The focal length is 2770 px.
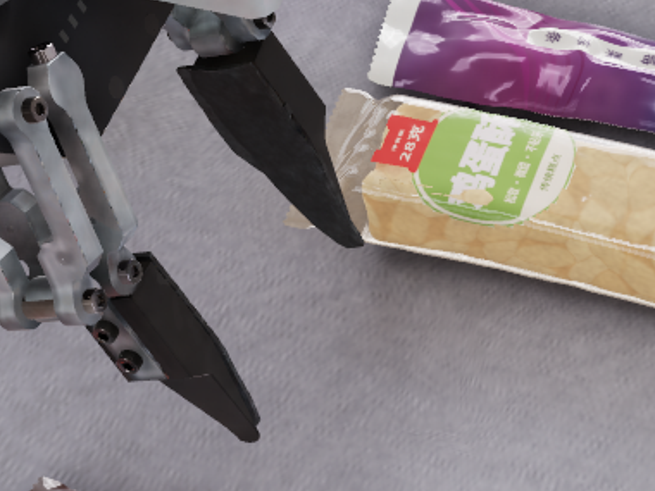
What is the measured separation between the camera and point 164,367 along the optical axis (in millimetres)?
608

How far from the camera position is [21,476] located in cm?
72.6

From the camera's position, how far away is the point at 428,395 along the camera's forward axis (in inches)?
29.19

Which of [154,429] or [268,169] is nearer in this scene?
[268,169]

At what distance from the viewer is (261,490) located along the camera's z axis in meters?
0.72

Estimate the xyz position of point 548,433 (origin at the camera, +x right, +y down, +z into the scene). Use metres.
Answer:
(0.058, 0.050, 0.733)

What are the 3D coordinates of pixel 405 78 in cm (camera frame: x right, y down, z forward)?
(2.3, -4.8, 80.0)

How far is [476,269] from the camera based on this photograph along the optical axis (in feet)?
2.52

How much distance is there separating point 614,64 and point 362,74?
0.07 meters

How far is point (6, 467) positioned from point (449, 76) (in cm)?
17.6

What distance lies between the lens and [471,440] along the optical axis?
73.2 centimetres

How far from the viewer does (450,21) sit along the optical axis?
2.668 ft

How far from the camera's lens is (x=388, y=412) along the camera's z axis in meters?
0.74

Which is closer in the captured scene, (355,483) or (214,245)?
(355,483)

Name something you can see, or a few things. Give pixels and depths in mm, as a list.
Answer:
- beige snack bar [383,147]: 759 mm

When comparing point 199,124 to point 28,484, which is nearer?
point 28,484

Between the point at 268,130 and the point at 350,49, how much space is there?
6.81 inches

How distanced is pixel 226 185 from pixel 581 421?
0.422 feet
